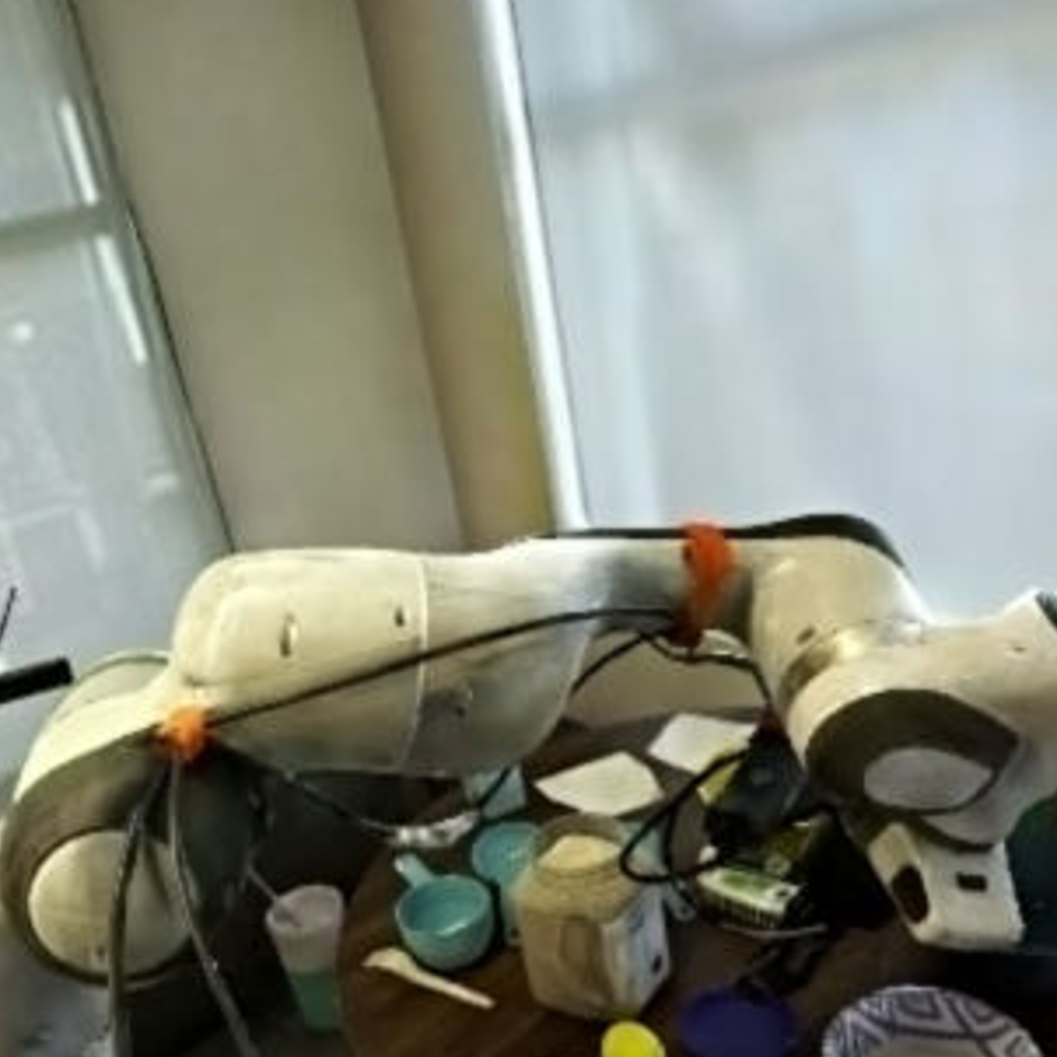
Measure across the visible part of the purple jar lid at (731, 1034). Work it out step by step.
Actual size ≈ 9.3 cm
Endpoints: (679, 1034), (798, 1034)
Size in pixels = 798 - 679 = 119 px
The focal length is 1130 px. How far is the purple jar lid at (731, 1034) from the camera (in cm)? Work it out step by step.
Depth = focal length · actual size / size in pixels = 1130 · 9.3 / 119 = 88.3 cm
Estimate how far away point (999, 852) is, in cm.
66.5
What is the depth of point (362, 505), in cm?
247.5
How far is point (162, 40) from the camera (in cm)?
201.7
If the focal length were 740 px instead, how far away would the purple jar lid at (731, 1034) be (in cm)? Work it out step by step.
Depth = focal length · actual size / size in pixels = 740 · 9.3 / 119 = 57.8 cm
